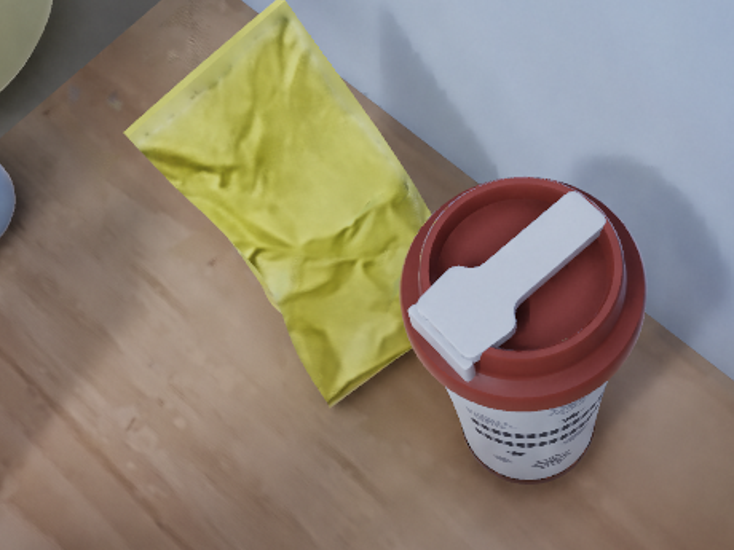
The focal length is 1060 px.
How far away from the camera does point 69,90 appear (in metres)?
0.647

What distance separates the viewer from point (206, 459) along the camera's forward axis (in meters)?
0.537

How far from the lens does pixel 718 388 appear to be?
20.12 inches

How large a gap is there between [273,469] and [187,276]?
0.397ft

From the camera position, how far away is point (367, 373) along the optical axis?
51.7 centimetres

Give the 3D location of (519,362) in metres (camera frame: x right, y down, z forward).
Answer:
(0.049, 0.028, 0.340)

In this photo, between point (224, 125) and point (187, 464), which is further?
point (187, 464)

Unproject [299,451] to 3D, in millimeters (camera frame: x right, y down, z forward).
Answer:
(-34, 89, 531)

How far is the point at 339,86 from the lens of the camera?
0.452 meters

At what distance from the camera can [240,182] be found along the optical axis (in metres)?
0.446

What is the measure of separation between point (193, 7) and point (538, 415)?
39.0cm

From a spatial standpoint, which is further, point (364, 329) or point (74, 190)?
point (74, 190)

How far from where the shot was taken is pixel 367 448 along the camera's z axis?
52.6 cm

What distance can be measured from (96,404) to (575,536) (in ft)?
0.836

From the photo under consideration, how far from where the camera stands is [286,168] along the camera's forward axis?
17.82 inches

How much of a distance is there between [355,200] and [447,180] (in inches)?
5.11

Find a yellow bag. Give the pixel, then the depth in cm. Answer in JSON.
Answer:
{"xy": [319, 187], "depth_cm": 45.9}

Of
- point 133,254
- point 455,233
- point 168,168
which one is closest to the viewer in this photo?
point 455,233
